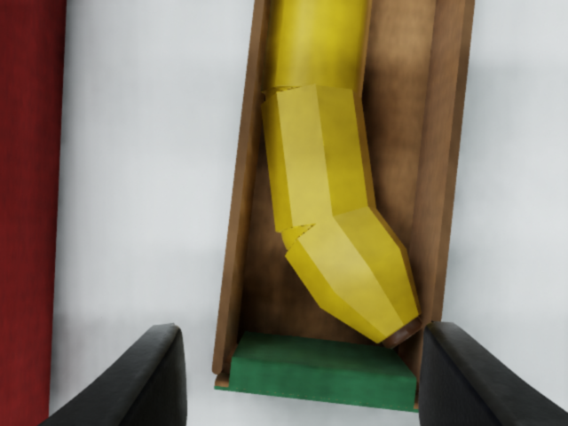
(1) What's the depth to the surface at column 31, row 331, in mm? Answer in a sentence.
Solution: That's 170 mm.
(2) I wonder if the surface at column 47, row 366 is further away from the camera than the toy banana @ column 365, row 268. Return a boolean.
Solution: true
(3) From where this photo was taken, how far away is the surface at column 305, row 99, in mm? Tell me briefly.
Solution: About 158 mm.
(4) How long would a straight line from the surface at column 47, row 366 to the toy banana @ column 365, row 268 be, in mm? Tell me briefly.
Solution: Just about 100 mm.
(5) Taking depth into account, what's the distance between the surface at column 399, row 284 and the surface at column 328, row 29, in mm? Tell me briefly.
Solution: About 67 mm.
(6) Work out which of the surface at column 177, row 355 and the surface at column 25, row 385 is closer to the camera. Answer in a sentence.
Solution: The surface at column 177, row 355 is in front.
